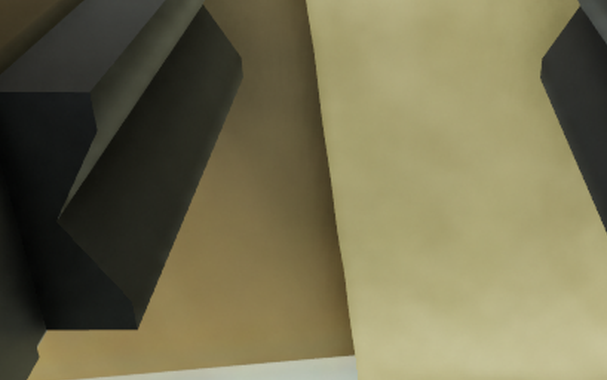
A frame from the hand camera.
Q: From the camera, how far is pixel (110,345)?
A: 18.7 centimetres.
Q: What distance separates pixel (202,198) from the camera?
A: 16.3 centimetres.
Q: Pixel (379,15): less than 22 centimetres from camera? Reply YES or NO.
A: YES.
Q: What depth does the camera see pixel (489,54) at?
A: 13.7 centimetres.
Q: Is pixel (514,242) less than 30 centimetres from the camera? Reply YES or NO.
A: YES.
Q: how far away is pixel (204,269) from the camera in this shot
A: 17.3 centimetres.
